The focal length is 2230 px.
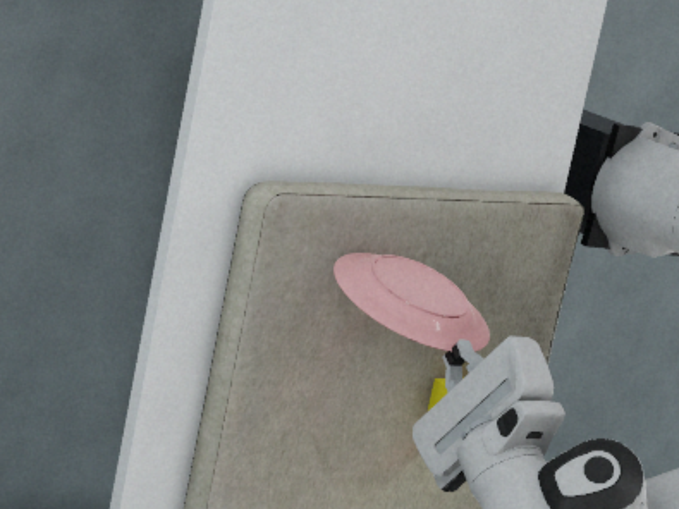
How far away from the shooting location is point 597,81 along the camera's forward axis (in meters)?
3.878

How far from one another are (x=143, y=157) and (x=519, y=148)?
29.70 inches

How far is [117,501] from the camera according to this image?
261.2cm

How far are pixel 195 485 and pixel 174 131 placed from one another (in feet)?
2.885

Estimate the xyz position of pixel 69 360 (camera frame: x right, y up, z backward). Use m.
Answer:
(-0.411, -0.161, -3.389)

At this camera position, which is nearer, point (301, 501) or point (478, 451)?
point (478, 451)

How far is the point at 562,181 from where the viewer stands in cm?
287.8

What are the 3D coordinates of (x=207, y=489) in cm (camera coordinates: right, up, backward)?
(-15.6, -27.6, -262.3)

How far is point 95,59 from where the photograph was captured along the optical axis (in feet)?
10.677

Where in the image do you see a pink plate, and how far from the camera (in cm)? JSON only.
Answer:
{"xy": [392, 301], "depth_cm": 252.1}

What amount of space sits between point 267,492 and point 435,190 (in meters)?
0.419

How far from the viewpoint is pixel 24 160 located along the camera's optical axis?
323.5 cm

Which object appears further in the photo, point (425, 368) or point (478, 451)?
point (425, 368)

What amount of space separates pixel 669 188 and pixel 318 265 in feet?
1.847

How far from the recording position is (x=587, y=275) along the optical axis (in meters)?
4.010

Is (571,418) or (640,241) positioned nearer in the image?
(640,241)

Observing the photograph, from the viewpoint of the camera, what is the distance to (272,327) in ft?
8.516

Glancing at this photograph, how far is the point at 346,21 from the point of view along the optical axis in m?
2.589
